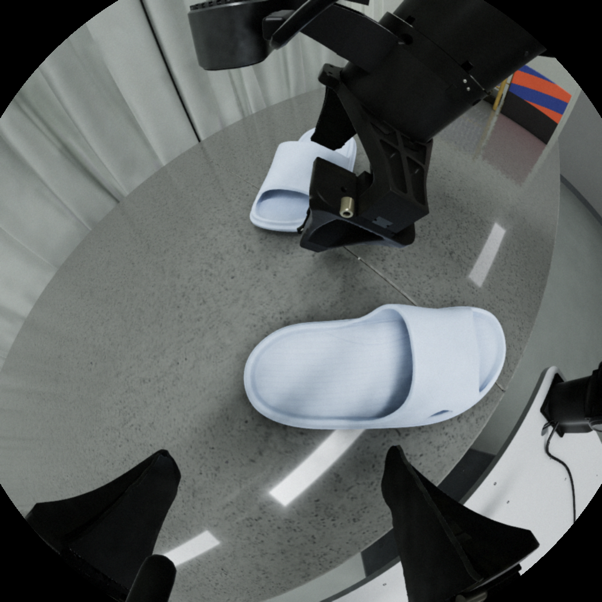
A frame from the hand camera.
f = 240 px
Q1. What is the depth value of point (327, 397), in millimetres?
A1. Estimated at 179 millimetres.

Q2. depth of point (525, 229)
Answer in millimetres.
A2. About 237 millimetres.

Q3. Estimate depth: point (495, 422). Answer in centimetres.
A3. It's about 81.0 centimetres away.

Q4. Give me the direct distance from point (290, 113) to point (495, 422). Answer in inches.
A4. ~56.6 inches

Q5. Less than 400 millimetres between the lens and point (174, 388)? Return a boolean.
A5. True

